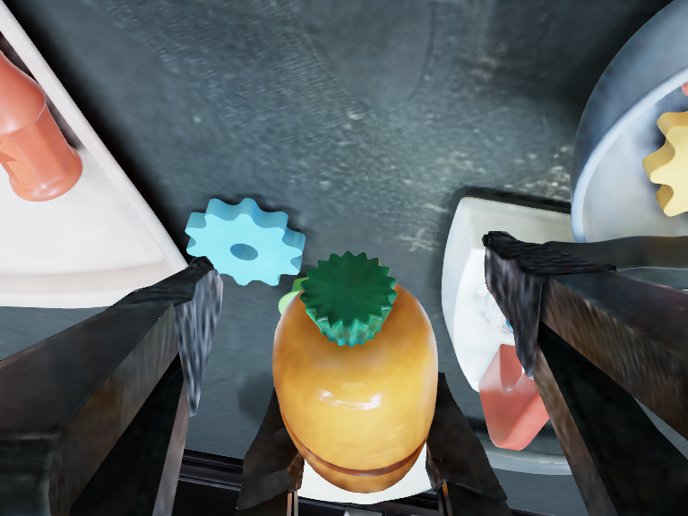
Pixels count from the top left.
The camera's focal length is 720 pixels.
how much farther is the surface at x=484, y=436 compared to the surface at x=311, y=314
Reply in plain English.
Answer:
It's 0.337 m farther away.
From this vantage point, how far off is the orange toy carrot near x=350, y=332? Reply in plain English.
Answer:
Maybe 0.126 m.
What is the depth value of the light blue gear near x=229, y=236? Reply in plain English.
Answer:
0.311 m.
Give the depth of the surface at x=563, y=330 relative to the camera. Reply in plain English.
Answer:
0.118 m or so.
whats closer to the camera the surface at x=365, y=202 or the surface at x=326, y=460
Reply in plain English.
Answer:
The closer one is the surface at x=326, y=460.
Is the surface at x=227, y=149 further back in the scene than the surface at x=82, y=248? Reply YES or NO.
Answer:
NO
